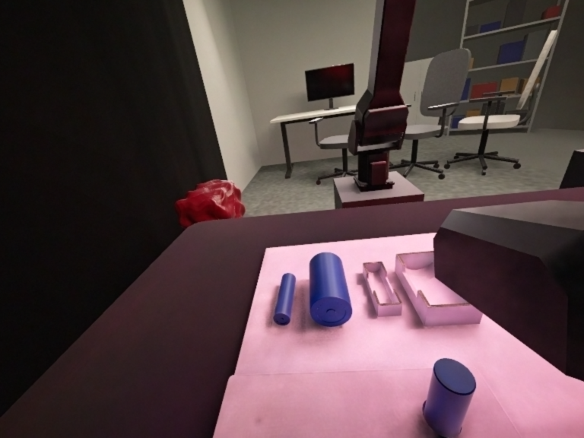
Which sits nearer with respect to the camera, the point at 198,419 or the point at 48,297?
the point at 198,419

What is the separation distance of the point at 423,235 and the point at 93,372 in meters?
0.348

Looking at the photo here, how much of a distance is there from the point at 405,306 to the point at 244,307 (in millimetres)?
146

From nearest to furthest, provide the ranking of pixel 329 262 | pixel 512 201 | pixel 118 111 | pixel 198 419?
pixel 198 419, pixel 329 262, pixel 512 201, pixel 118 111

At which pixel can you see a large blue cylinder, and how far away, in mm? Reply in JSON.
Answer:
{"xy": [322, 297], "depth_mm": 177}

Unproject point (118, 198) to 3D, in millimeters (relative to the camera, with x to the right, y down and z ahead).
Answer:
(-785, -91, 1070)

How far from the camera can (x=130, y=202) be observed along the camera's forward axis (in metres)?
1.134

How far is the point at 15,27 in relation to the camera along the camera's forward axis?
0.738 metres

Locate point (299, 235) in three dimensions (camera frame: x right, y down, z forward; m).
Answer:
(0.011, 0.023, 0.338)

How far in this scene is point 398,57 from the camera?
31.9 cm

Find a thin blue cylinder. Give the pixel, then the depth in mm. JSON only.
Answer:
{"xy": [285, 297], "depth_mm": 207}

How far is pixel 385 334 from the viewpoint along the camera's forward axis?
179 mm

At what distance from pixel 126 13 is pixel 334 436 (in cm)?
179.3

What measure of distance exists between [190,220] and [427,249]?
0.830 meters

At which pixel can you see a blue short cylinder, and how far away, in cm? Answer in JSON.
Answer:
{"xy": [457, 382], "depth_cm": 10.2}

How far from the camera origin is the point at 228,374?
0.174 metres

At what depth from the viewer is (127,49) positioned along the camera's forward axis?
3.877 ft

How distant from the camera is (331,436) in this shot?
0.391 ft

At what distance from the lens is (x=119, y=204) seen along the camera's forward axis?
3.530 ft

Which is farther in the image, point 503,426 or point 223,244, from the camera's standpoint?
point 223,244
